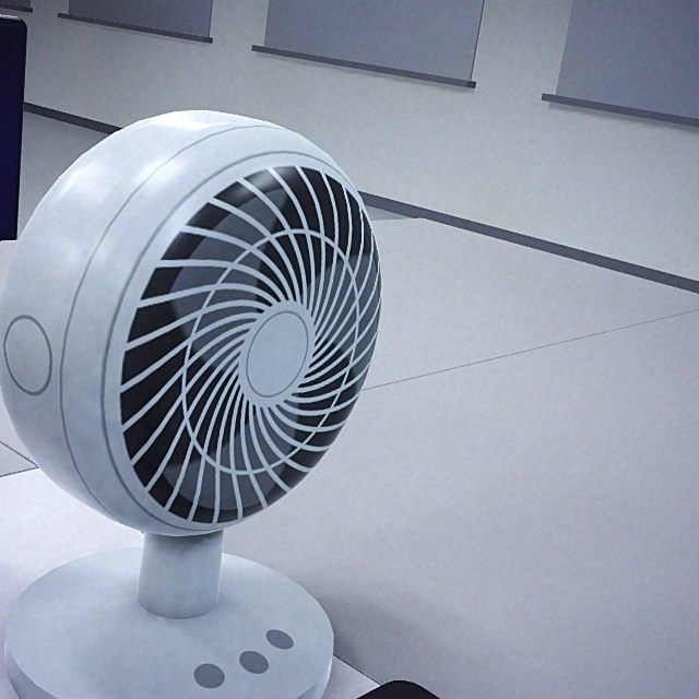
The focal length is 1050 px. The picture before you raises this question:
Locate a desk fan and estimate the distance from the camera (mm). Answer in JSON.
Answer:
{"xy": [205, 247], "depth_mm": 400}

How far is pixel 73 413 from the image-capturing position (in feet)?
1.30

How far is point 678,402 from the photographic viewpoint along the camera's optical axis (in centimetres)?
105.5

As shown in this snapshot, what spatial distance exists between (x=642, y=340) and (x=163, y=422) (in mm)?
980

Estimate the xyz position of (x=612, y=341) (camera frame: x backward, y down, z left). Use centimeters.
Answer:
(-125.9, -1.0, -31.6)

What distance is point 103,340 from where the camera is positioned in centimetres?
38.7

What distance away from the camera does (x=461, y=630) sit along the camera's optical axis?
581 millimetres

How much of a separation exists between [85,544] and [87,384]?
251 mm

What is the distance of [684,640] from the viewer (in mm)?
605

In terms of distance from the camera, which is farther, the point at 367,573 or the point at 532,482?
the point at 532,482

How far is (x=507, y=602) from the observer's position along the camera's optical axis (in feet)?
2.03

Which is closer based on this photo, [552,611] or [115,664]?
[115,664]

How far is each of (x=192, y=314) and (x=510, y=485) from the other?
442mm

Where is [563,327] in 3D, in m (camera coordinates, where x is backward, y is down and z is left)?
(-1.292, -0.028, -0.264)

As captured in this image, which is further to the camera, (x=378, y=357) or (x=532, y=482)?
(x=378, y=357)

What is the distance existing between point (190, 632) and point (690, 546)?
39.3cm

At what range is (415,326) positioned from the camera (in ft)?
3.93

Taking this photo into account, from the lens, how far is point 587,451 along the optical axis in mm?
882
